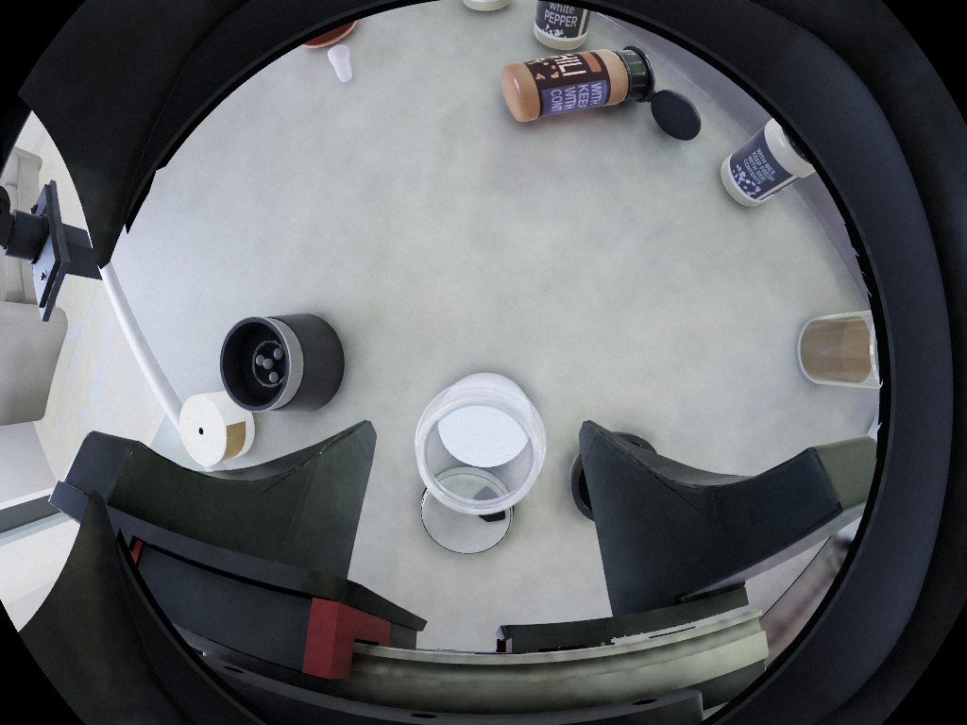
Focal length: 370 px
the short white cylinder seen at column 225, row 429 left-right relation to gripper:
left
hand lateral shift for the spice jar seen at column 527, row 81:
0.03 m to the right
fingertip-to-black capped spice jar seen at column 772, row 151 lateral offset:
0.17 m to the right
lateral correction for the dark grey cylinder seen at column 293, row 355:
left
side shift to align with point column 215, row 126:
0.24 m to the left
